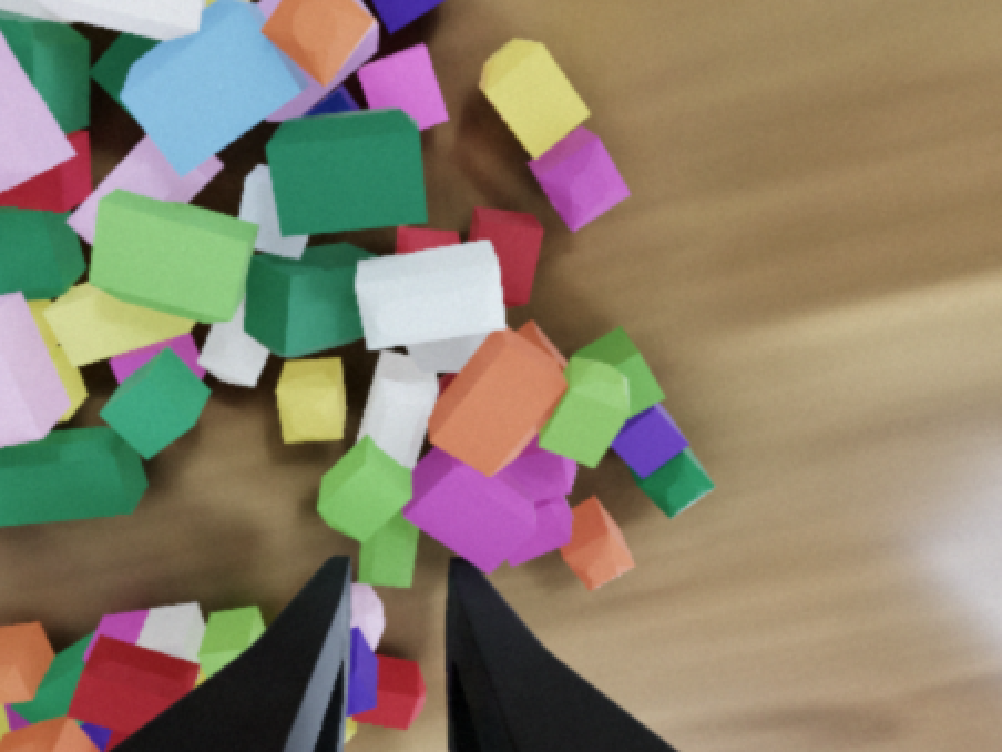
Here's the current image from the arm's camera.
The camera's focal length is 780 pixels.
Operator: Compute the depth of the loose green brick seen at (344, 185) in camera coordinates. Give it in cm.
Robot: Depth: 8.4 cm.
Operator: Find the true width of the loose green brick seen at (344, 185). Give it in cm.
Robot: 1.6 cm, roughly.
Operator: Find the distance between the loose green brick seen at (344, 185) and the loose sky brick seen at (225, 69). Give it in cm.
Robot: Looks like 1.6 cm.
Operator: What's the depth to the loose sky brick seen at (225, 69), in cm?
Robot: 8.0 cm.
